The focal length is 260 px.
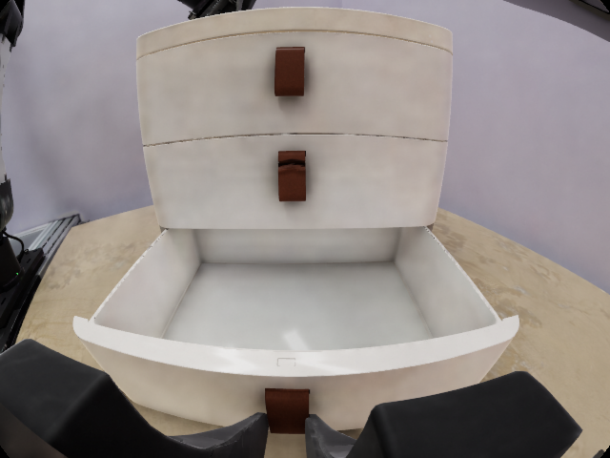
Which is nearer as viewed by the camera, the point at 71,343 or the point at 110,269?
the point at 71,343

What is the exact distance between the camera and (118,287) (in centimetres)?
13.8

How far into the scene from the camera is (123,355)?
0.094m

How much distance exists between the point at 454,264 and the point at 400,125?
0.110m

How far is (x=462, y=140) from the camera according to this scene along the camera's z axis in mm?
410

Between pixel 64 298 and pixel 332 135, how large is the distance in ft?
1.171

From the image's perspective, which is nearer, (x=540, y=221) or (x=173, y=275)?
(x=173, y=275)

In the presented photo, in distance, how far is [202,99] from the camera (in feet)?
0.532

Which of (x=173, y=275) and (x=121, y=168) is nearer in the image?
(x=173, y=275)

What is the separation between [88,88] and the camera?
1.168 feet

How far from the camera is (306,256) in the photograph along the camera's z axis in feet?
0.928

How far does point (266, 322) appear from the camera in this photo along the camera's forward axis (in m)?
0.206

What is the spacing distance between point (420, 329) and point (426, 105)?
182 mm

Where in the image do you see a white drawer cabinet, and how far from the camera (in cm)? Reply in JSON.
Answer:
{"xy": [335, 159], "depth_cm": 18.5}

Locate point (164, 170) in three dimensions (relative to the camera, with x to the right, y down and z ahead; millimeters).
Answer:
(-115, -48, 186)

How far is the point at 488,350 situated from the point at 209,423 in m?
0.170

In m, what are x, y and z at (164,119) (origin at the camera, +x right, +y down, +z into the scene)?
(-0.110, -0.085, 0.168)

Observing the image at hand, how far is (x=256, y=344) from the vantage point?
7.28 inches
